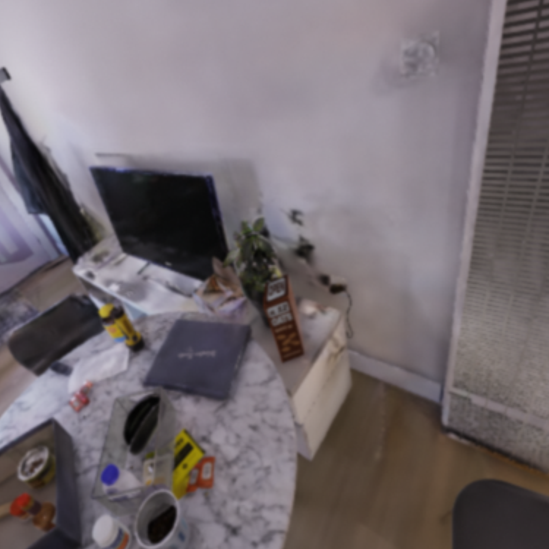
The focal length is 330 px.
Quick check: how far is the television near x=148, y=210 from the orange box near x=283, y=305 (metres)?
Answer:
0.90 m
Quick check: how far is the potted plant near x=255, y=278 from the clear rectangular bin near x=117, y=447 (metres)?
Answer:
0.65 m
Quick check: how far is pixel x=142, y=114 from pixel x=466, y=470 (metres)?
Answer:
2.08 m
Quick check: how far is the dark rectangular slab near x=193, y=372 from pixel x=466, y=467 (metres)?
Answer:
1.18 m
